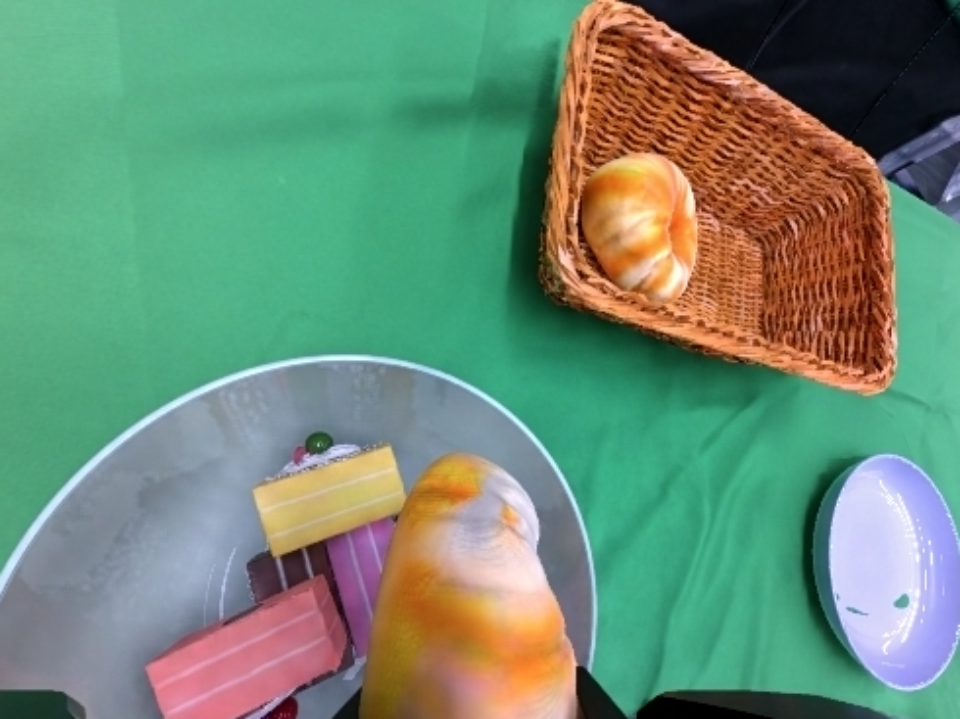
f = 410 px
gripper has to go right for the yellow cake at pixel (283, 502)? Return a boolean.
false
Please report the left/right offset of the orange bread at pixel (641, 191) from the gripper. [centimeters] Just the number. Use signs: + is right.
+10.2
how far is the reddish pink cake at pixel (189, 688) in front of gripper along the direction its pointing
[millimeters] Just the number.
46
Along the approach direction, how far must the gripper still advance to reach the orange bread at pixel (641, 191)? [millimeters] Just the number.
187
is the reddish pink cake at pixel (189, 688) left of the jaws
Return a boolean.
true
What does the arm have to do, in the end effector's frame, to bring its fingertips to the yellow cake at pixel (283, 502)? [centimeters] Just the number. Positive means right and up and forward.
-9.0, +1.5, +8.4
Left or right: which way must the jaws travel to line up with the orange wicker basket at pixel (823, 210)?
right
